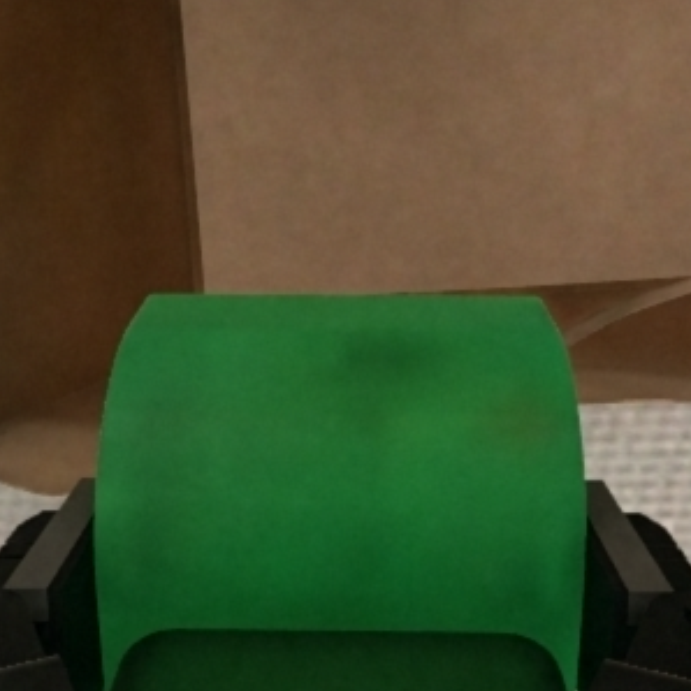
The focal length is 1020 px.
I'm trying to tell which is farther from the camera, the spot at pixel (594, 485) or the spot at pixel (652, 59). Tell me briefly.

It's the spot at pixel (652, 59).

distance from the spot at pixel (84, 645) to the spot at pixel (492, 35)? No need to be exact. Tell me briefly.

Somewhere around 15 in.

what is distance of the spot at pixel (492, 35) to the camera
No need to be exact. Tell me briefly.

Somewhere near 18 in.

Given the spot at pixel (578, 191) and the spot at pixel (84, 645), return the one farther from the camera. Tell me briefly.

The spot at pixel (578, 191).

